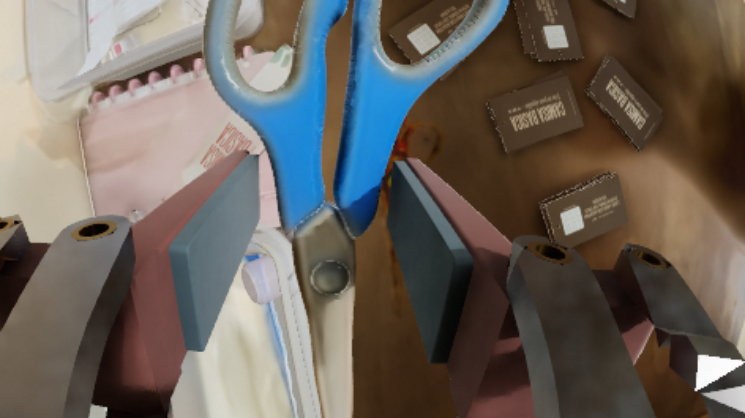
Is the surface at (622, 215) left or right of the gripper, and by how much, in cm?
right: 29.2 cm
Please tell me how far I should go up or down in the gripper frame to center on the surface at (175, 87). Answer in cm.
up: 2.3 cm
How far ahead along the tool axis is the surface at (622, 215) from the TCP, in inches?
7.6 in
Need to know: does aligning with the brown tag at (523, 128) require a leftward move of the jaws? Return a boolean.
false
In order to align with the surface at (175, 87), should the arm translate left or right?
left
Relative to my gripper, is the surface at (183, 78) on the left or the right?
left
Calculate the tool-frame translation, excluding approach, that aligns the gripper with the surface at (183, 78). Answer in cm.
left: 13.6 cm and up: 3.2 cm
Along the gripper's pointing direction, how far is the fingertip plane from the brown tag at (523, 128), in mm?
231 mm
